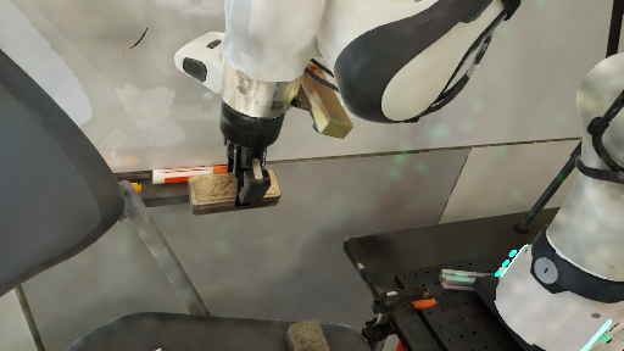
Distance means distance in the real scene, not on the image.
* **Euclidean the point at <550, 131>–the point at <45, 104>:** 43.7 inches
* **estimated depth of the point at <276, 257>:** 34.5 inches
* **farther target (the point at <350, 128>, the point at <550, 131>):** the point at <550, 131>
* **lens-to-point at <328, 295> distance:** 41.4 inches
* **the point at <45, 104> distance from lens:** 16.2 inches
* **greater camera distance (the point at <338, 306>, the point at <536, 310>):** the point at <338, 306>
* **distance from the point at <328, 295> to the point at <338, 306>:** 3.0 inches
